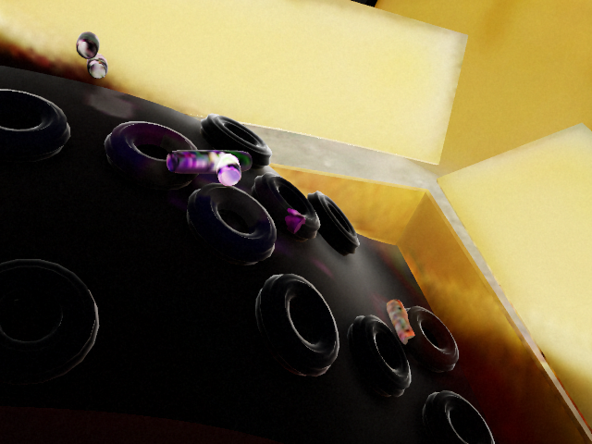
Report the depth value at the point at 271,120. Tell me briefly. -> About 18.2 inches.
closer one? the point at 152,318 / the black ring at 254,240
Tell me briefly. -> The point at 152,318, by the look of it.
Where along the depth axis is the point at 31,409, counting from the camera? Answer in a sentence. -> It's about 8.4 inches away.
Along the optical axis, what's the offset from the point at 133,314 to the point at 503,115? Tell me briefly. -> Roughly 33.3 inches farther from the camera.
